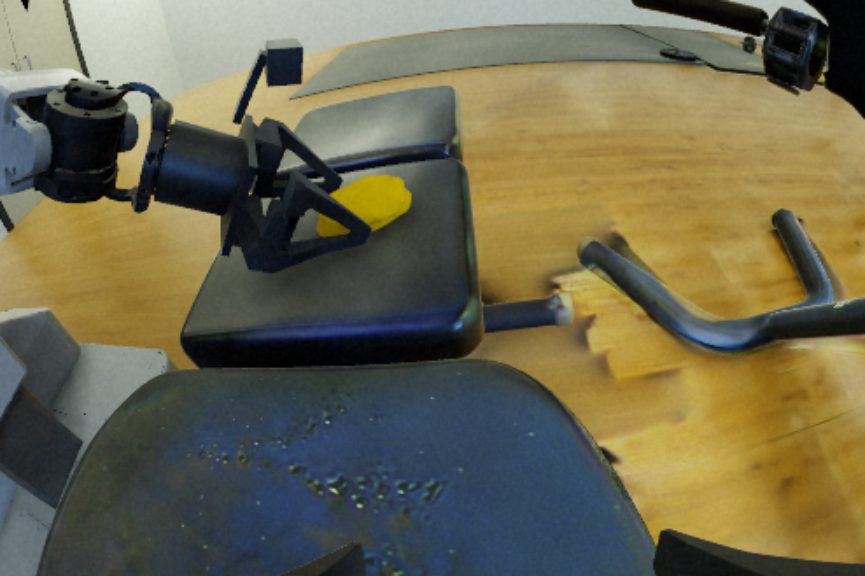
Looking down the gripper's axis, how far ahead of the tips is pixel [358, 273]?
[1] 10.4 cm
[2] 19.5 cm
[2]

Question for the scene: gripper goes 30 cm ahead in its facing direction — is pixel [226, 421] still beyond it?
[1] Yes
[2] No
[2]

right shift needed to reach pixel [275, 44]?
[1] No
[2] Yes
[1]

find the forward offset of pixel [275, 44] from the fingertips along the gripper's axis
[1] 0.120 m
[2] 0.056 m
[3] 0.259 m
[1]

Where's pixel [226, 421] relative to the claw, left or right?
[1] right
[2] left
[2]

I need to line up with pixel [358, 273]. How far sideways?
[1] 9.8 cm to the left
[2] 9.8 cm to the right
[1]

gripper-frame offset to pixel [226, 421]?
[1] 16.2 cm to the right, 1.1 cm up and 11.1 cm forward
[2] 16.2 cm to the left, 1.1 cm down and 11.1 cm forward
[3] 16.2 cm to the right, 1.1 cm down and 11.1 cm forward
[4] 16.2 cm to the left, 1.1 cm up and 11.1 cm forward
[2]

